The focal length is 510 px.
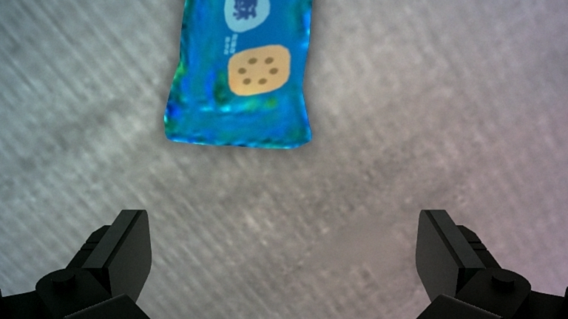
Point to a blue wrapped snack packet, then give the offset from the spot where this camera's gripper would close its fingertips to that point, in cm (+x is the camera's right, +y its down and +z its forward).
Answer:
[257, 67], offset (-1.3, -6.6, 7.2)

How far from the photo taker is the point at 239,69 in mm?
238

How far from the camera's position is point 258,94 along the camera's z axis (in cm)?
24.9

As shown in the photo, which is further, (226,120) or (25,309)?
(226,120)

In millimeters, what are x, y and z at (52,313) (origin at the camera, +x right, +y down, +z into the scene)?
(-48, 32, 106)

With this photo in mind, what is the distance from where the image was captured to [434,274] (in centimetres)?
14.5

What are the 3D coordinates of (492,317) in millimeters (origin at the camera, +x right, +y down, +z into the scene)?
(39, 30, 97)

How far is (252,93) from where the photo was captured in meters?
0.247

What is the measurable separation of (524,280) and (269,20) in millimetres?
163

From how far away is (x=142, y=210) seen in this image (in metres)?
0.156

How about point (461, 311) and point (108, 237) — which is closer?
point (461, 311)

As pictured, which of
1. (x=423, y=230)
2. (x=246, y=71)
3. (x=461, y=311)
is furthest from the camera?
(x=246, y=71)

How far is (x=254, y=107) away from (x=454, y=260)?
0.145 m

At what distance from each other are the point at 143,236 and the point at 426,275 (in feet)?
0.283

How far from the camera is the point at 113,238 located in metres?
0.139

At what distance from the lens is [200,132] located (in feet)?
0.855

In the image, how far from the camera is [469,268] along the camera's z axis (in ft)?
0.410

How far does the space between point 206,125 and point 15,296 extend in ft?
0.485
